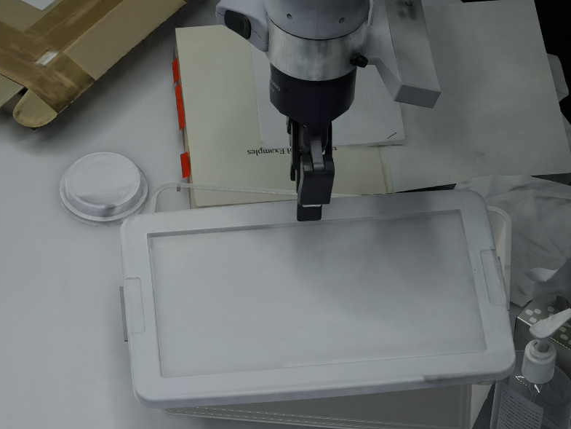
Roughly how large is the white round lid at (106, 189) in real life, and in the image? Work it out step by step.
Physical size: about 8.8 cm
Endpoints: (58, 189), (148, 189)
Size in pixels = 148 - 58 = 90 px
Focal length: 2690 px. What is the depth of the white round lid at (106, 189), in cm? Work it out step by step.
Depth = focal length * physical size / size in pixels = 2690 * 8.8 / 90 = 263.0 cm
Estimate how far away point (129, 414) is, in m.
2.458
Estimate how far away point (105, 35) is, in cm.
267.0
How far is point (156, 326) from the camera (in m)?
2.367
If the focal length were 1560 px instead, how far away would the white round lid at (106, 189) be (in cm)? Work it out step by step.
Depth = focal length * physical size / size in pixels = 1560 * 8.8 / 90 = 152.5 cm
